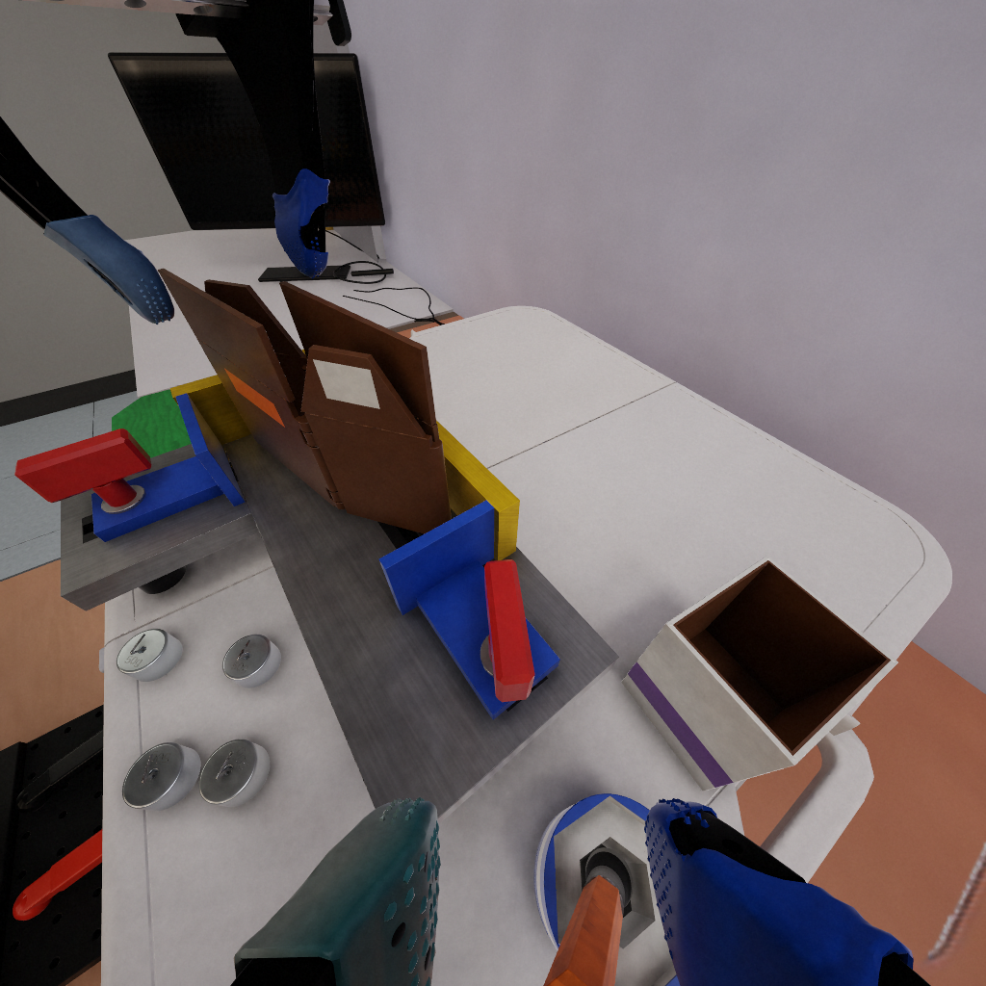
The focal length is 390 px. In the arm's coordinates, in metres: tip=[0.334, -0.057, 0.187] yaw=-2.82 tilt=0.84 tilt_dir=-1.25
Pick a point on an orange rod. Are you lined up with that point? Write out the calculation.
Orange rod: at (588, 965)
Going straight down, the gripper lands at: (513, 839)
Error right in the image: about 0.011 m
Error up in the image: about -0.023 m
Image right, in the arm's axes = (cos(yaw), sin(yaw)) = (cos(-2.82), sin(-2.82)) = (-0.949, -0.316)
Image up, in the arm's axes = (-sin(yaw), cos(yaw)) = (0.316, -0.949)
Move = error right * image right + error up * image up = 0.011 * (-0.949, -0.316) + (-0.023) * (0.316, -0.949) = (-0.018, 0.018) m
Goal = tip + move = (0.334, -0.057) + (-0.018, 0.018) = (0.316, -0.039) m
Distance to move = sqrt((-0.018)^2 + 0.018^2) = 0.025 m
Lined up (within 0.02 m)? 0.025 >= 0.02, so no
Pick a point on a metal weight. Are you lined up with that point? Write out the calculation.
Metal weight: at (163, 656)
Going straight down, the gripper lands at: (513, 839)
Error right in the image: about -0.188 m
Error up in the image: about 0.073 m
Image right, in the arm's axes = (cos(yaw), sin(yaw)) = (cos(-2.82), sin(-2.82)) = (-0.949, -0.316)
Image up, in the arm's axes = (-sin(yaw), cos(yaw)) = (0.316, -0.949)
Move = error right * image right + error up * image up = -0.188 * (-0.949, -0.316) + 0.073 * (0.316, -0.949) = (0.201, -0.010) m
Goal = tip + move = (0.334, -0.057) + (0.201, -0.010) = (0.535, -0.067) m
Distance to move = sqrt(0.201^2 + (-0.010)^2) = 0.201 m
Lined up (within 0.02 m)? 0.201 >= 0.02, so no
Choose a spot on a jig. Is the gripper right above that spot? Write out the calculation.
Jig: at (487, 651)
Going straight down, the gripper lands at: (513, 839)
Error right in the image: about -0.012 m
Error up in the image: about 0.056 m
Image right, in the arm's axes = (cos(yaw), sin(yaw)) = (cos(-2.82), sin(-2.82)) = (-0.949, -0.316)
Image up, in the arm's axes = (-sin(yaw), cos(yaw)) = (0.316, -0.949)
Move = error right * image right + error up * image up = -0.012 * (-0.949, -0.316) + 0.056 * (0.316, -0.949) = (0.029, -0.049) m
Goal = tip + move = (0.334, -0.057) + (0.029, -0.049) = (0.363, -0.106) m
Distance to move = sqrt(0.029^2 + (-0.049)^2) = 0.057 m
Lined up (within 0.02 m)? 0.057 >= 0.02, so no
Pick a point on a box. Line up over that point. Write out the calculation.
Box: at (769, 687)
Going straight down, the gripper lands at: (513, 839)
Error right in the image: about 0.137 m
Error up in the image: about 0.061 m
Image right, in the arm's axes = (cos(yaw), sin(yaw)) = (cos(-2.82), sin(-2.82)) = (-0.949, -0.316)
Image up, in the arm's axes = (-sin(yaw), cos(yaw)) = (0.316, -0.949)
Move = error right * image right + error up * image up = 0.137 * (-0.949, -0.316) + 0.061 * (0.316, -0.949) = (-0.111, -0.101) m
Goal = tip + move = (0.334, -0.057) + (-0.111, -0.101) = (0.223, -0.158) m
Distance to move = sqrt((-0.111)^2 + (-0.101)^2) = 0.150 m
Lined up before the move (within 0.02 m)? 0.150 >= 0.02, so no
